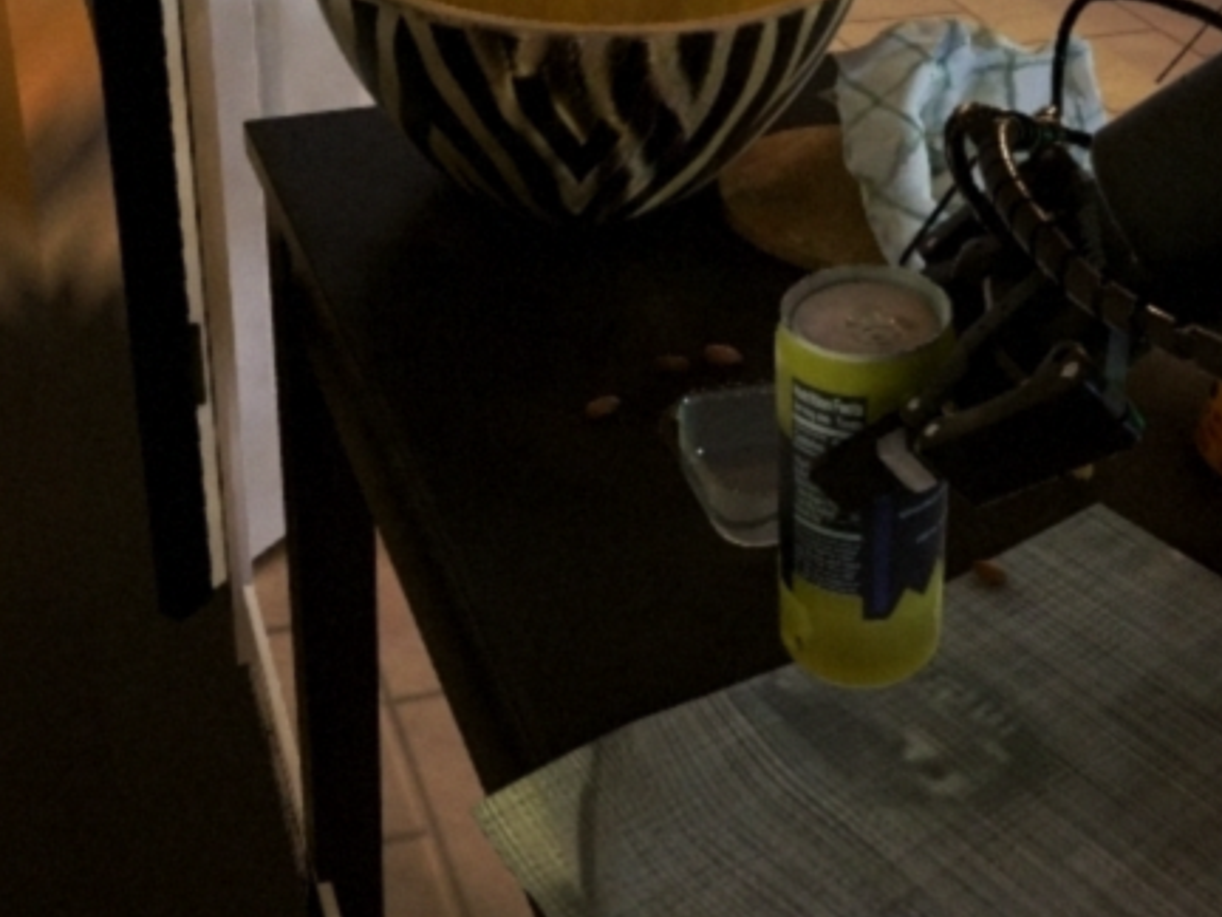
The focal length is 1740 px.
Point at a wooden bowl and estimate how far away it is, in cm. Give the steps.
Location: (632, 35)
Endpoints: (331, 33), (836, 33)
Size in the image = 836 − 331 = 505 px
Physical size ≈ 26.0 cm
Depth = focal length × physical size / size in the image = 1740 × 26.0 / 505 = 89.6 cm
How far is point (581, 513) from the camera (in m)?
0.759
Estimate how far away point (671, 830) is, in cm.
60.0
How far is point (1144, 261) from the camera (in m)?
0.489
